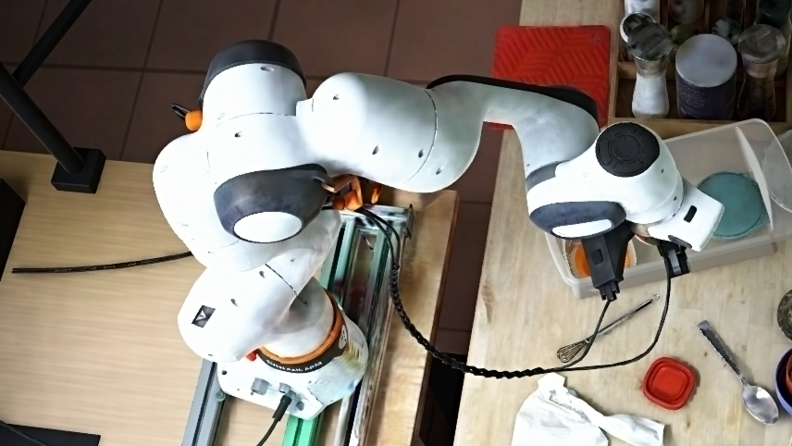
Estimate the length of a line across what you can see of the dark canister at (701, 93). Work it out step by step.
True size ~ 8.3 cm
Endpoints: (677, 93), (734, 94)
Size in pixels = sqrt((734 - 677)**2 + (94 - 93)**2) = 57 px
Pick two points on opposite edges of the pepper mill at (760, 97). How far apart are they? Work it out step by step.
True size ~ 5.2 cm
Endpoints: (739, 97), (775, 98)
Size in pixels = sqrt((775 - 739)**2 + (98 - 97)**2) = 36 px
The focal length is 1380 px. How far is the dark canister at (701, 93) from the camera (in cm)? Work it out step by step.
Distance from the camera = focal length * true size / size in pixels = 1380 * 8.3 / 57 = 200.9 cm
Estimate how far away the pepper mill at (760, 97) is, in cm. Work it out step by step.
Distance from the camera = focal length * true size / size in pixels = 1380 * 5.2 / 36 = 199.3 cm
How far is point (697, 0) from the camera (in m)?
2.110
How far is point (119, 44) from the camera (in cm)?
342.0
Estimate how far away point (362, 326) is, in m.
2.041
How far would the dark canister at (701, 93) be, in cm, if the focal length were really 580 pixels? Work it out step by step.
Distance from the camera = focal length * true size / size in pixels = 580 * 8.3 / 57 = 84.5 cm
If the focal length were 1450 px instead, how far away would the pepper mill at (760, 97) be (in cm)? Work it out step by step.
Distance from the camera = focal length * true size / size in pixels = 1450 * 5.2 / 36 = 209.4 cm
